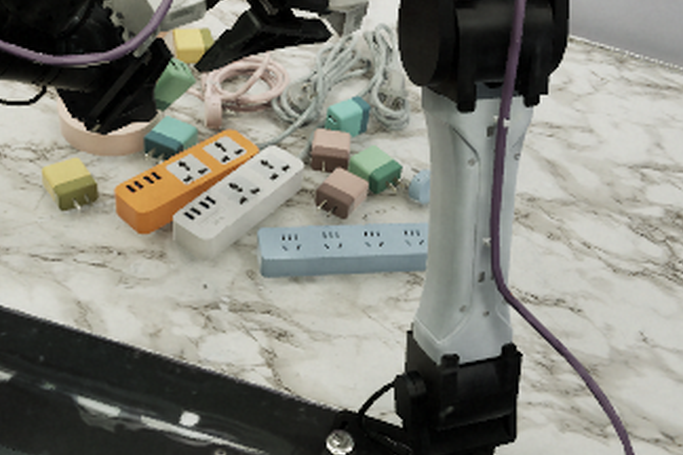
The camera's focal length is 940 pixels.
(1) Tell me how wide the white power strip @ (254, 199) is. No need to be exact.
Solution: Roughly 6cm.
(2) Roughly how far is the orange power strip @ (190, 169) from the blue power strip @ (281, 258) in the actual scene? No need to be exact.
Solution: ~15cm
